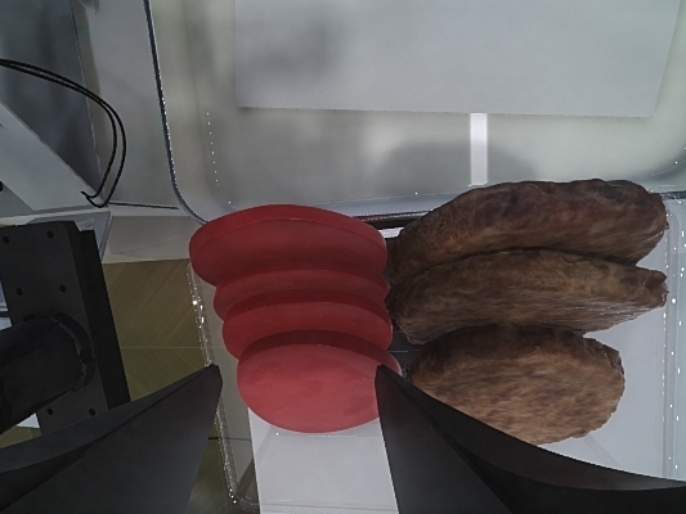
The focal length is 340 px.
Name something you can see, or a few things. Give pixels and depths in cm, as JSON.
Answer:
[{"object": "brown patty", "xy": [559, 300], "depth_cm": 11.6}, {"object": "red tomato slice", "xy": [312, 316], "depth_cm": 14.7}]

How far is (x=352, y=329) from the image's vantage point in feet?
0.518

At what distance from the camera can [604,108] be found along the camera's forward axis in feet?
0.541

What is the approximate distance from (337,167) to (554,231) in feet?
0.364

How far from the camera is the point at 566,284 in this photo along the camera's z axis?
108 millimetres

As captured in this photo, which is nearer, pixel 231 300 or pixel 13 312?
pixel 231 300

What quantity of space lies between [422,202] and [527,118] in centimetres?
6.2

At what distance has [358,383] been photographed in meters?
0.173

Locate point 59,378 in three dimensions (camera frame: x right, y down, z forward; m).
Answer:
(-0.194, 0.083, 0.220)

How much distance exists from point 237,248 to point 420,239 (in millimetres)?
66

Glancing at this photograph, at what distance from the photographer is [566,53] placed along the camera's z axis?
162 mm

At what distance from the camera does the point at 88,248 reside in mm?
249

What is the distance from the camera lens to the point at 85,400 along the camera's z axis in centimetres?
25.3

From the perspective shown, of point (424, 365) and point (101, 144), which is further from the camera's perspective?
point (101, 144)

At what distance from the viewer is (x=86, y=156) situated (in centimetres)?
43.1

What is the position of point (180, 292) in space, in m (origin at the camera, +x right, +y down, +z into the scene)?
(-0.552, 0.120, 1.123)

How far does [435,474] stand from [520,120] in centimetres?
16.4

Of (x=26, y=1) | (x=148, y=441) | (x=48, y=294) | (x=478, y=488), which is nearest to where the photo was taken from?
(x=478, y=488)
